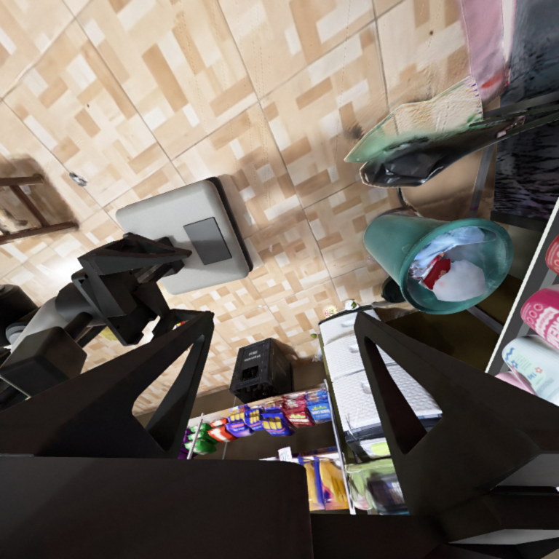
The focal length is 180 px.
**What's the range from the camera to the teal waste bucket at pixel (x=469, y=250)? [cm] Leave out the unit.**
70.2

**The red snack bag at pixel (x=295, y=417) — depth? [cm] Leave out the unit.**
103.6

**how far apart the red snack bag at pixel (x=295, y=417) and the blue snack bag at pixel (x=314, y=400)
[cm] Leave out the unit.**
13.8

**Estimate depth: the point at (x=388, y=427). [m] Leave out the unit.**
0.082

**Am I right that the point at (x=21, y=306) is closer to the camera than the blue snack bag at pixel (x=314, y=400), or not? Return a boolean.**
True

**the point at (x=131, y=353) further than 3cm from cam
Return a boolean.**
True

